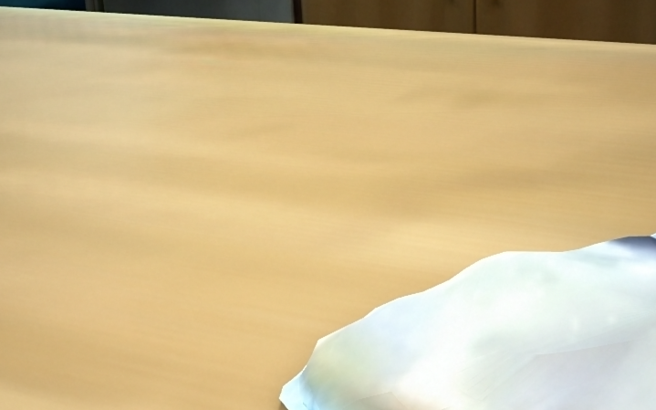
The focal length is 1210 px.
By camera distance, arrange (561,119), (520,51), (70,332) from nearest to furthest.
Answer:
(70,332) → (561,119) → (520,51)

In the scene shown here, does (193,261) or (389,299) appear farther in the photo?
(193,261)

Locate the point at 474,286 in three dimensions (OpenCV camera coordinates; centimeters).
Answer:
(3.1, 1.7, 25.4)

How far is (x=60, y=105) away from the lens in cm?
51.6

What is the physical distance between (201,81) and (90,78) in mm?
56

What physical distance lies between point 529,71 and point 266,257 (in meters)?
0.205

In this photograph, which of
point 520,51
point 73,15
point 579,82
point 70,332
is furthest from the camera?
point 73,15

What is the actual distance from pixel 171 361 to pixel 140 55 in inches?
12.48

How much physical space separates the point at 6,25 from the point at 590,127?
0.368 m

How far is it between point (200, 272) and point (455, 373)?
0.123 m

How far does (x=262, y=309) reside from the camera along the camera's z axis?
0.320 m

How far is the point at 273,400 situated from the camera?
276 mm

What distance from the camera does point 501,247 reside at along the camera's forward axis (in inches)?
13.66

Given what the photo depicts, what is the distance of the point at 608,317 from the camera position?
0.761 ft

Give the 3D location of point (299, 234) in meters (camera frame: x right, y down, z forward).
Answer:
(-0.009, 0.009, 0.366)

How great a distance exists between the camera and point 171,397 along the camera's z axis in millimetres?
280

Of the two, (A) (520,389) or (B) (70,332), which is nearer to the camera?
(A) (520,389)

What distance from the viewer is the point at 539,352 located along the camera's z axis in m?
0.228

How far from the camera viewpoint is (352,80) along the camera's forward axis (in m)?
0.520

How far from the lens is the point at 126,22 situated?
0.660m

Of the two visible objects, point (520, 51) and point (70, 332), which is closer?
point (70, 332)

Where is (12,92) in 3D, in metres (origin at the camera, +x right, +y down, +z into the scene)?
(-0.142, -0.050, 0.540)

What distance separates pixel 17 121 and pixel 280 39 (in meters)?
0.153
